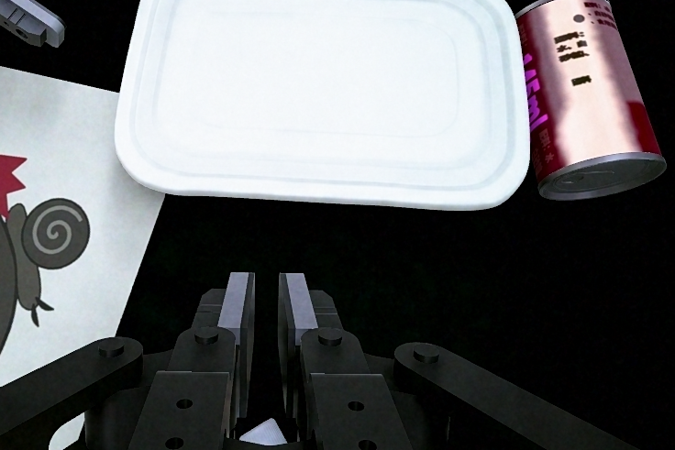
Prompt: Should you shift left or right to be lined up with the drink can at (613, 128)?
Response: right

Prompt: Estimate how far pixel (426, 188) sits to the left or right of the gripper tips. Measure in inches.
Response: 2.7 in to the right

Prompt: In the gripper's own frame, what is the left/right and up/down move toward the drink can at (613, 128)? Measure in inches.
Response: 5.8 in to the right, 1.6 in up

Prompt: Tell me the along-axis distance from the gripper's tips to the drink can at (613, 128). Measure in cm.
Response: roughly 9.6 cm

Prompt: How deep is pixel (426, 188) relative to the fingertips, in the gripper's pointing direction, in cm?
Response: roughly 9.2 cm

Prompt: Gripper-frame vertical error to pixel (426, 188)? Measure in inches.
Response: 0.6 in up

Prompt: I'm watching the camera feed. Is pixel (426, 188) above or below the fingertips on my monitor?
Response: above

